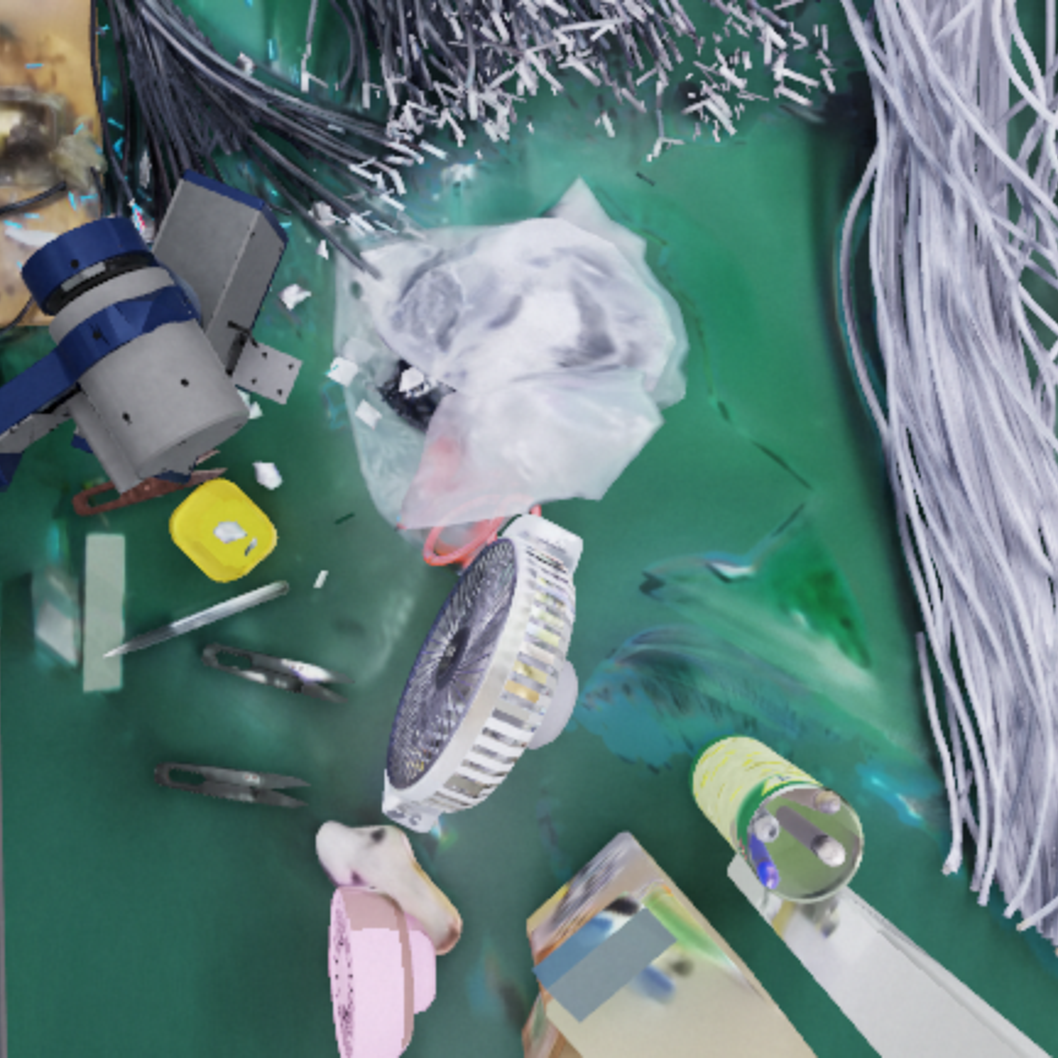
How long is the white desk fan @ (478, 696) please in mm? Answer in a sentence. The true length of the white desk fan @ (478, 696), not its pixel size, is 198 mm.
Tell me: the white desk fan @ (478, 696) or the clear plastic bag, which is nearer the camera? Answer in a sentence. Of the white desk fan @ (478, 696) and the clear plastic bag, the camera is closer to the white desk fan.
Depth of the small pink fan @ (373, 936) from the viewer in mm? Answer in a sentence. Relative to the camera, the small pink fan @ (373, 936) sits at a depth of 812 mm.
